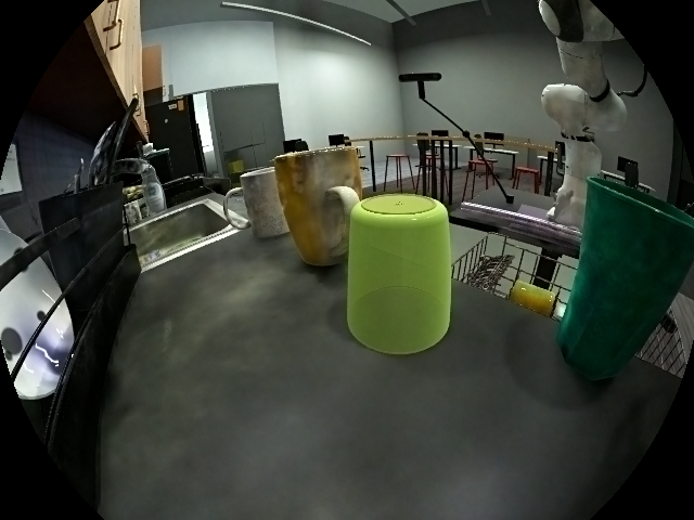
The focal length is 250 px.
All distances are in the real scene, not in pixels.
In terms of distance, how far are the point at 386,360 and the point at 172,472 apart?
146mm

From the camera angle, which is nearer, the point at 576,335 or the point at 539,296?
the point at 576,335

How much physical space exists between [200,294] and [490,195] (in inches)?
42.78

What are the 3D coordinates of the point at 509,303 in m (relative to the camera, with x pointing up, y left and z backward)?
(-0.036, -0.132, -0.168)

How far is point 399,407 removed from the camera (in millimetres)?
111

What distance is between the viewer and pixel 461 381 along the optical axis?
0.12m

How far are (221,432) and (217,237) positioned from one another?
13.35 inches

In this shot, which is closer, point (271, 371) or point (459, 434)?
point (459, 434)

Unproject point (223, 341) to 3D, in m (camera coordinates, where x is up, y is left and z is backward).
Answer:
(-0.063, 0.095, -0.165)

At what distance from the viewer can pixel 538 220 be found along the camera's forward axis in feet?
1.67

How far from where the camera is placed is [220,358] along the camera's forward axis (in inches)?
5.91

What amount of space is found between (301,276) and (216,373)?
128mm

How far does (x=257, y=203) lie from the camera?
1.058ft

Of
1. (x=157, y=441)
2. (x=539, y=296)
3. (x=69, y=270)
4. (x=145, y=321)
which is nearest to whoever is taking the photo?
(x=157, y=441)

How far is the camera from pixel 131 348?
0.15 metres

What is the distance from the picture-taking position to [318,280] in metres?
0.23

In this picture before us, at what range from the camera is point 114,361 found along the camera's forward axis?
136 millimetres

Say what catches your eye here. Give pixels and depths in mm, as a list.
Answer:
- dishwasher wire rack (495,278): 403 mm
- yellow mug (318,185): 204 mm
- utensil (99,161): 162 mm
- light green cup (397,281): 125 mm
- black dish rack (101,332): 131 mm
